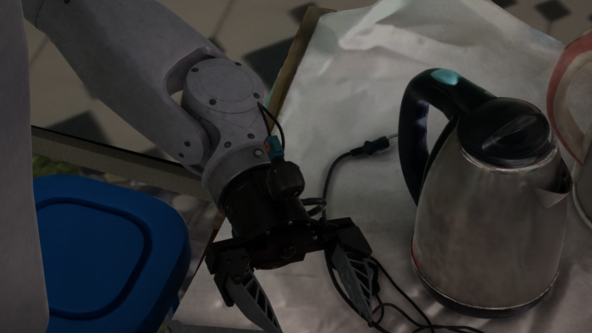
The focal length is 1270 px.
* **sensor-to-steel kettle at <464, 214> distance:** 4.3 feet
* **the black power cord at <381, 146>-to-point at <182, 263> depth gap:** 0.9 feet
* **depth order the point at <117, 286> vs the point at <506, 272> - farther:** the point at <117, 286>
* **the point at <238, 281> to the black power cord at <381, 146> straight line:** 1.7 feet
* **depth of the point at <196, 88>:** 3.9 feet
